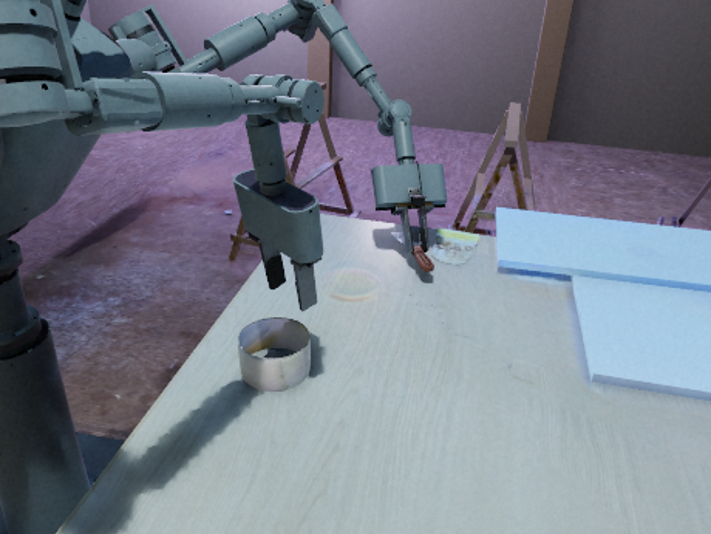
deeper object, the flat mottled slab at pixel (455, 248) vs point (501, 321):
the flat mottled slab at pixel (455, 248)
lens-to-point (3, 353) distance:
1184mm
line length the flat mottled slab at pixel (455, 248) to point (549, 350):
392mm
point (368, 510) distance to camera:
781mm
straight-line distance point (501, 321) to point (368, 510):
504mm
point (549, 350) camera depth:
1090mm
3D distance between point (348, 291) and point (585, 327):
449mm
